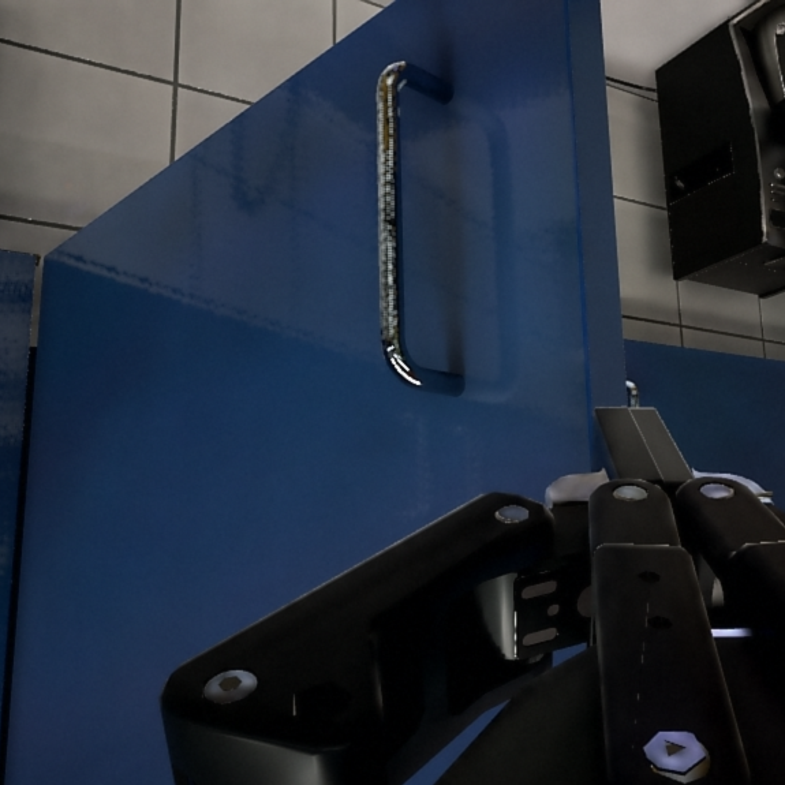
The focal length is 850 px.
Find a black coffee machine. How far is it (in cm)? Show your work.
Position in the image: (746, 235)
Endpoints: (742, 9), (769, 297)
Apparent size = √((769 - 742)² + (297 - 9)²) = 289 px
Actual size ≈ 43.4 cm
Depth = focal length × actual size / apparent size = 850 × 43.4 / 289 = 127.6 cm
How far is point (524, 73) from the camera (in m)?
0.26
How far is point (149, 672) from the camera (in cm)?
38.5
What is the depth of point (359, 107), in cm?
32.5
